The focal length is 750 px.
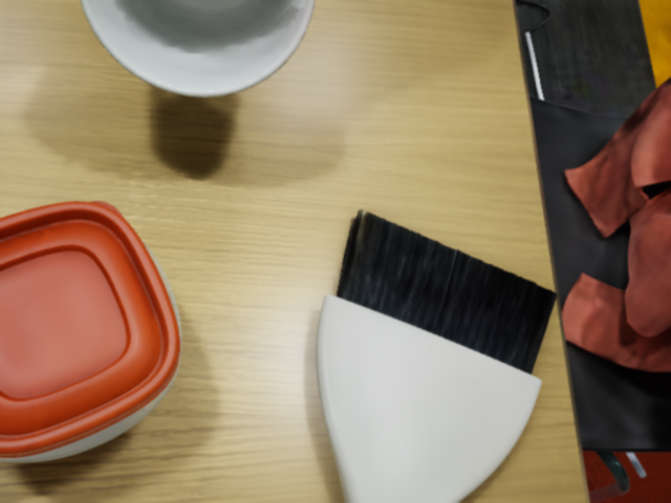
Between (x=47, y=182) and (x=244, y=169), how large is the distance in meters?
0.123

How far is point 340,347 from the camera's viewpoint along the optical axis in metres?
0.442

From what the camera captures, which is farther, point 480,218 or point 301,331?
point 480,218

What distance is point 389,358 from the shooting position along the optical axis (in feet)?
1.458

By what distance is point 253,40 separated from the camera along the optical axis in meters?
0.452

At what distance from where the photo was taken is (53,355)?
1.155 feet

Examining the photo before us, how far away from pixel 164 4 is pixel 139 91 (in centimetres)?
6.6

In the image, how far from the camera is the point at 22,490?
1.311 ft

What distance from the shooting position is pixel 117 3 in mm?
424

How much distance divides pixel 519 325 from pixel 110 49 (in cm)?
29.6

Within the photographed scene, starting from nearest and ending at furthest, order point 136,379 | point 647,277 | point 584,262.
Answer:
1. point 136,379
2. point 647,277
3. point 584,262

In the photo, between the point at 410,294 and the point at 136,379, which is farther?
the point at 410,294

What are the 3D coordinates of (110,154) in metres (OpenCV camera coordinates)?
(-0.144, -0.062, 0.476)

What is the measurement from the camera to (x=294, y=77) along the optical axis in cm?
52.8

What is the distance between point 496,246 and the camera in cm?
51.9

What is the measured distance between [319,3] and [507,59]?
15.2cm

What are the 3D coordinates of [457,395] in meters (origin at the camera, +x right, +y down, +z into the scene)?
(0.073, 0.086, 0.446)

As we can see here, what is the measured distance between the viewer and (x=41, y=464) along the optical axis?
406 millimetres

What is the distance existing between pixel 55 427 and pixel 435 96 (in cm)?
35.0

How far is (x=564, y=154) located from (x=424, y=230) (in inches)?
17.73

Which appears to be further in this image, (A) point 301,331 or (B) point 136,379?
(A) point 301,331

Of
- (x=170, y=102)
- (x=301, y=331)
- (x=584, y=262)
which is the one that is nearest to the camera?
(x=301, y=331)

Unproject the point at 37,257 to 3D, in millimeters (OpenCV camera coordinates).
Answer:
(-146, 3, 366)
